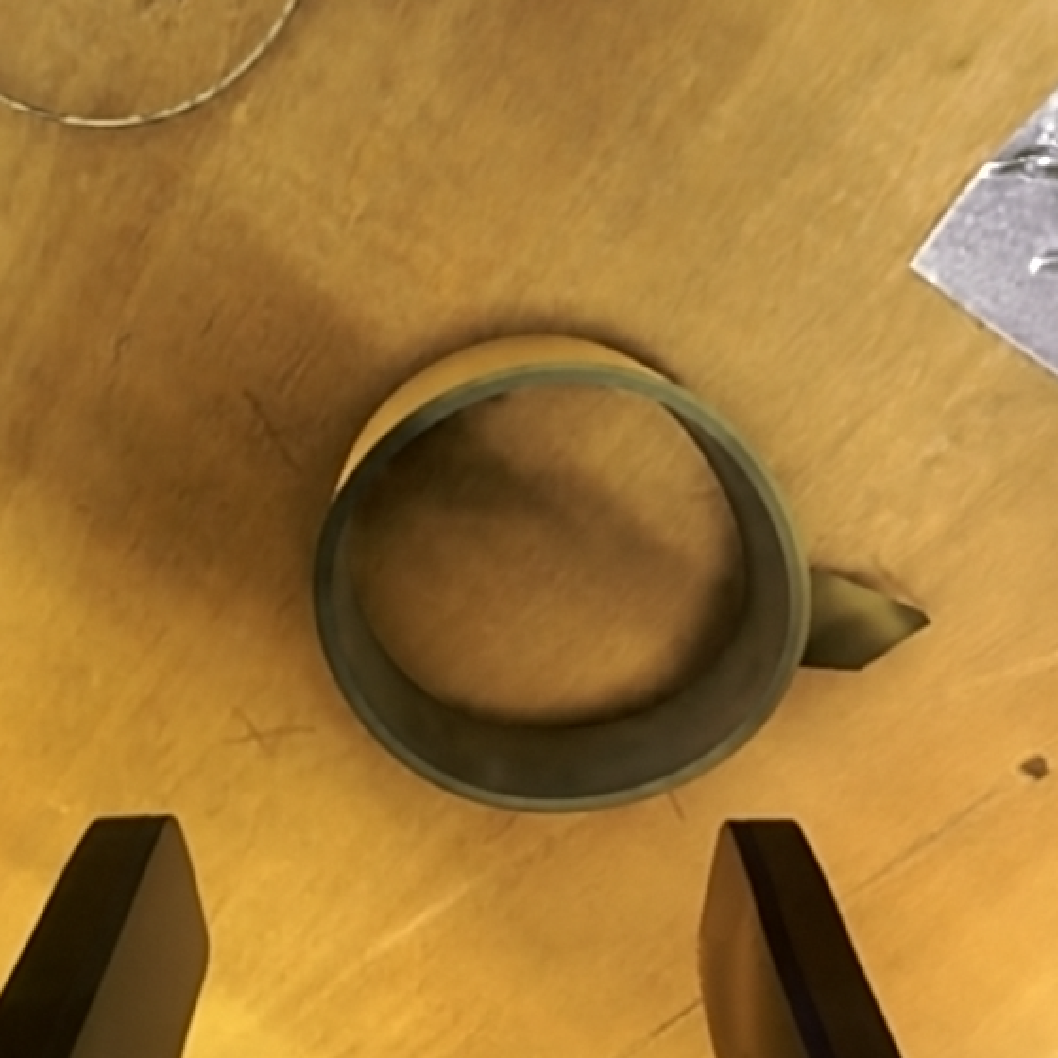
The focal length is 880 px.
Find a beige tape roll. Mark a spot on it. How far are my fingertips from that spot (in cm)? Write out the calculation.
Where the fingertips would meet: pixel (445, 859), depth ≈ 9.0 cm
Beige tape roll: pixel (607, 777), depth ≈ 16.8 cm
Ahead = object depth - fingertip depth = 16.8 - 9.0 = 7.8 cm
Right of the fingertips ≈ 2.8 cm
Down from the fingertips ≈ 0.4 cm
Straight-line distance = sqrt(ahead^2 + right^2 + down^2) = sqrt(7.8^2 + 2.8^2 + 0.4^2) = 8.3 cm
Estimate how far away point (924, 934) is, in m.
0.21
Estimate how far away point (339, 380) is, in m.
0.16
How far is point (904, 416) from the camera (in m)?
0.16
